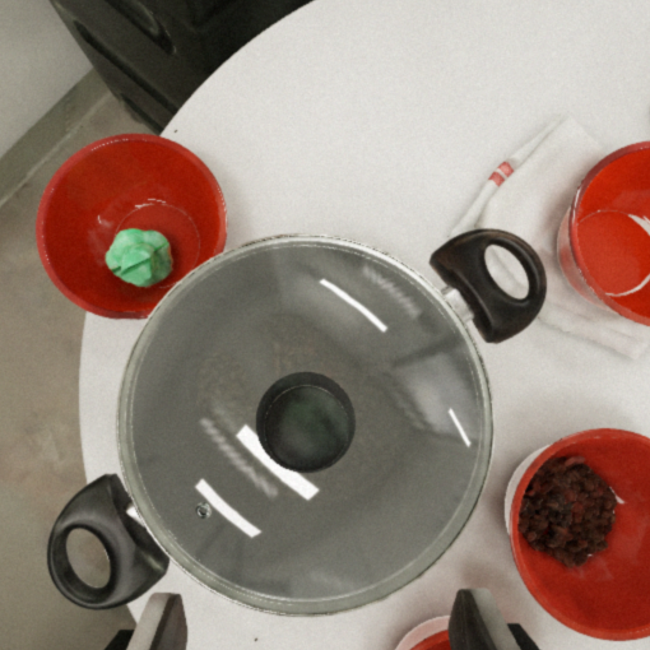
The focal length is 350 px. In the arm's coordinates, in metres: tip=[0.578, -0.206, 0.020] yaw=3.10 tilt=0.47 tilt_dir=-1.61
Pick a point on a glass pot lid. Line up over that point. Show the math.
Glass pot lid: at (241, 386)
Where the gripper would land: (307, 465)
Offset right in the picture ≈ -0.040 m
Offset up in the picture ≈ 0.045 m
Picture right, in the arm's axes = (cos(yaw), sin(yaw)) = (cos(3.10), sin(3.10)) = (-0.999, 0.042)
Picture up, in the arm's axes = (-sin(yaw), cos(yaw)) = (-0.042, -0.999)
Move = offset right × picture right + offset up × picture up = -0.040 × (-0.999, 0.042) + 0.045 × (-0.042, -0.999) = (0.038, -0.047) m
Goal = tip + move = (0.578, -0.206) + (0.038, -0.047) = (0.616, -0.253) m
Distance to move = √(0.038² + (-0.047)²) = 0.060 m
Lined up to begin with (within 0.02 m)? 0.060 ≥ 0.02, so no
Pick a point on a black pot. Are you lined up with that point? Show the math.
Black pot: at (125, 538)
Where the gripper would land: (307, 465)
Offset right in the picture ≈ -0.120 m
Offset up in the picture ≈ -0.056 m
Picture right, in the arm's axes = (cos(yaw), sin(yaw)) = (cos(3.10), sin(3.10)) = (-0.999, 0.042)
Picture up, in the arm's axes = (-sin(yaw), cos(yaw)) = (-0.042, -0.999)
Move = offset right × picture right + offset up × picture up = -0.120 × (-0.999, 0.042) + (-0.056) × (-0.042, -0.999) = (0.122, 0.051) m
Goal = tip + move = (0.578, -0.206) + (0.122, 0.051) = (0.700, -0.155) m
Distance to move = √(0.122² + 0.051²) = 0.132 m
Lined up (within 0.02 m)? 0.132 ≥ 0.02, so no
